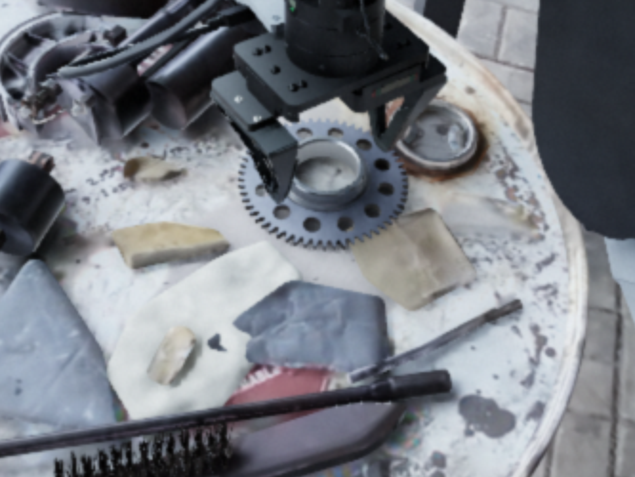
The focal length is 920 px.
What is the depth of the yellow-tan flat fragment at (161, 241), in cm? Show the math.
Actual size: about 6.4 cm
Edges: (118, 250), (216, 230)
Size in pixels = sqrt((216 - 118)^2 + (250 - 230)^2) = 100 px
Depth = focal length * actual size / size in pixels = 920 * 6.4 / 100 = 58.9 cm
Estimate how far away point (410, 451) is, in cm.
54.0
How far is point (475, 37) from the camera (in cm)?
213.7
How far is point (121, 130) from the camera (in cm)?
62.4
